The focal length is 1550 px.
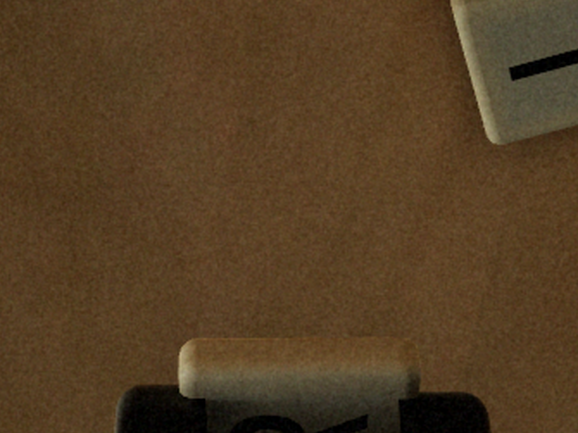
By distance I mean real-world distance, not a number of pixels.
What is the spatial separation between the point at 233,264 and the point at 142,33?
1.32 inches

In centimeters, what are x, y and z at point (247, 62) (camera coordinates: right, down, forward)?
(-0.4, -1.5, 15.6)

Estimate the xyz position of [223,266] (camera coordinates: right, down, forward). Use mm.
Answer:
(-7, 6, 175)

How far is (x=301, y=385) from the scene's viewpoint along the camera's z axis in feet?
0.392

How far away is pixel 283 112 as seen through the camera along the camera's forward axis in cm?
16.1

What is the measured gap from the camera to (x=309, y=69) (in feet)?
0.516

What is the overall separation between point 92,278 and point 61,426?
0.026 metres

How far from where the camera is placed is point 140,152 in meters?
0.163

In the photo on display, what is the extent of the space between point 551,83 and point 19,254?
0.200ft

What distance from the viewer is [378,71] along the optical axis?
0.158m

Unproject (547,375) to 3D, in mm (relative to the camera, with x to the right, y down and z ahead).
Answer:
(32, 19, 192)

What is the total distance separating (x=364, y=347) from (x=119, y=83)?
0.049 meters

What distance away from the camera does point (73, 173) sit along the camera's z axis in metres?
0.165

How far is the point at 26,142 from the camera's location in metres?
0.161

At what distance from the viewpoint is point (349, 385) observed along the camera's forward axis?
120 mm

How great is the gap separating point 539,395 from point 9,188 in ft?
0.236

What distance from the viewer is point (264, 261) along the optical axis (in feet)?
0.575
